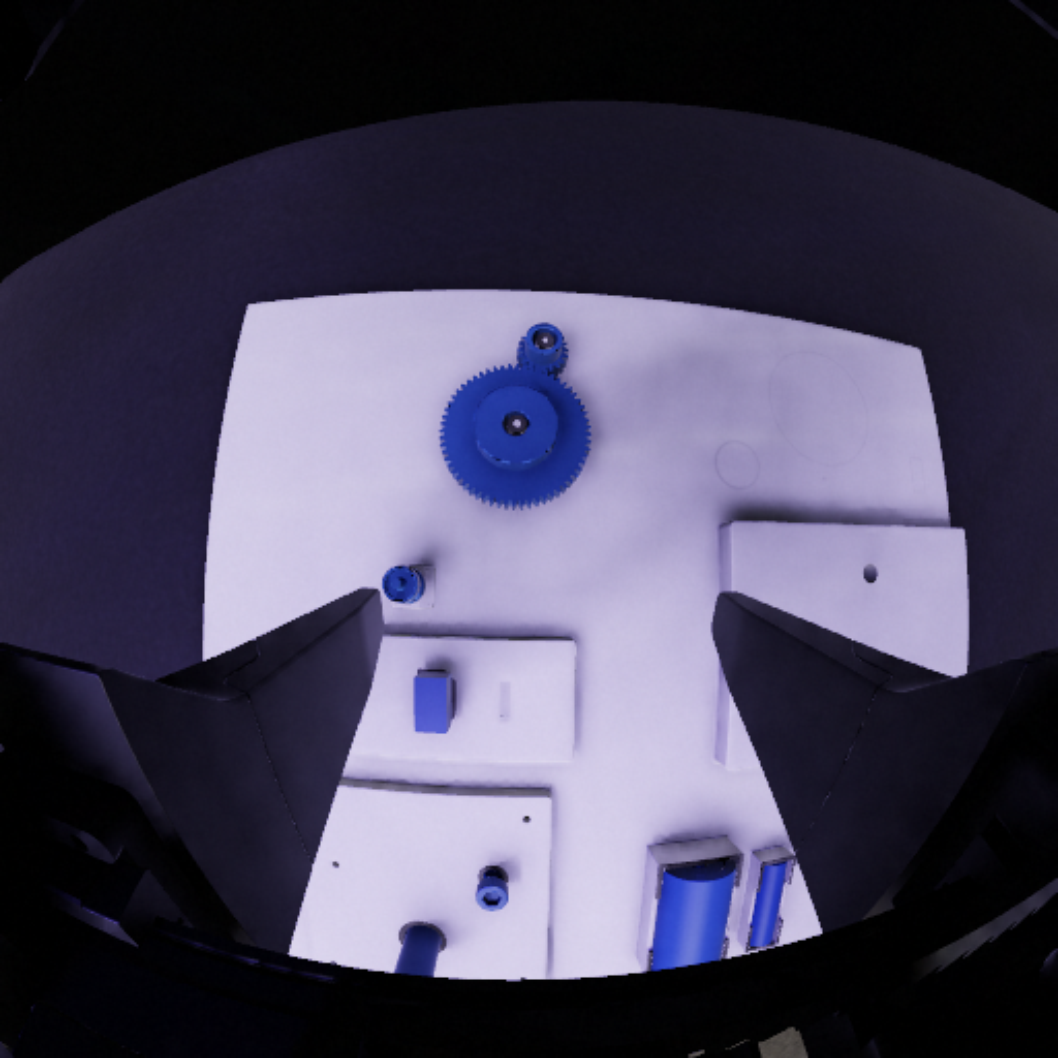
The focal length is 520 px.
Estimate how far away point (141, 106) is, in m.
0.423
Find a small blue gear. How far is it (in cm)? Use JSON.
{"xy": [546, 356], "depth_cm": 20.7}
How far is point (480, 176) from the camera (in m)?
0.250
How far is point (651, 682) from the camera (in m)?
0.208
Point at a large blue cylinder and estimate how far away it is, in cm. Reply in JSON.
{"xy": [687, 941], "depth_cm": 16.1}
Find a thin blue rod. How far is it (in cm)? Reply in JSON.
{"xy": [769, 916], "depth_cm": 17.9}
